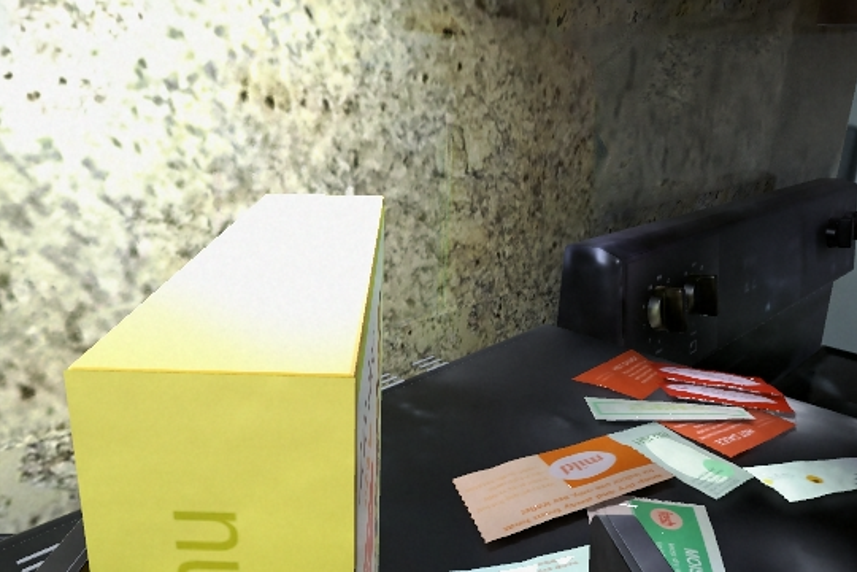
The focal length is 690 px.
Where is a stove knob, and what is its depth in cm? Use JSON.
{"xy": [697, 294], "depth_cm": 67.4}
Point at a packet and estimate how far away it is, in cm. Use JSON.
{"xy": [532, 483], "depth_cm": 34.4}
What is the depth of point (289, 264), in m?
0.14
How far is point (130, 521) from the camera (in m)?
0.09
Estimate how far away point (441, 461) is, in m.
0.37
